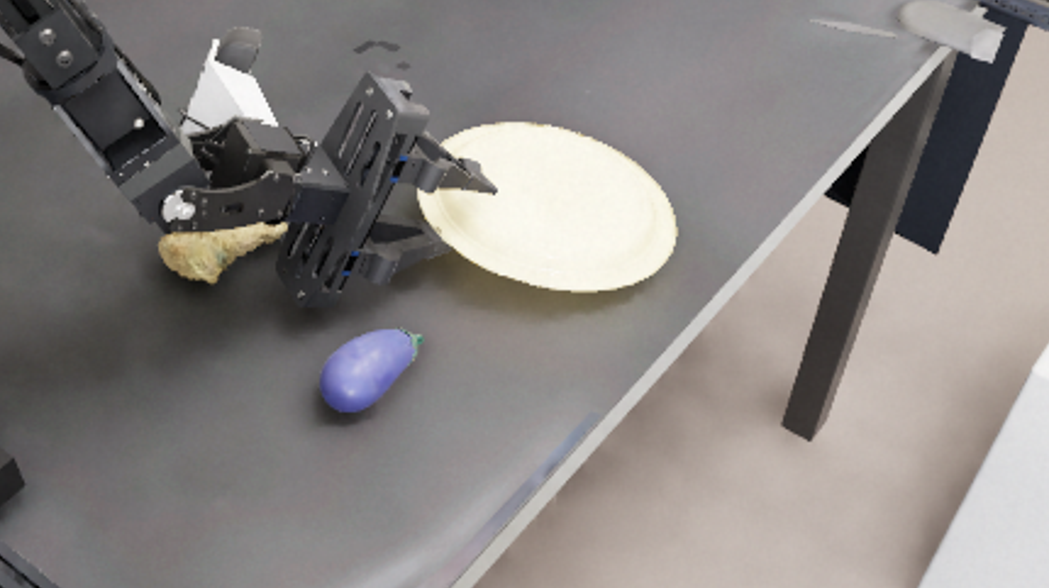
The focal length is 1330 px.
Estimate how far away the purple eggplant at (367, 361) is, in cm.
79.4
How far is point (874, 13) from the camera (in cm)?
106.0
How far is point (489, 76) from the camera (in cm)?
101.6
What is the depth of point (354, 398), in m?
0.783
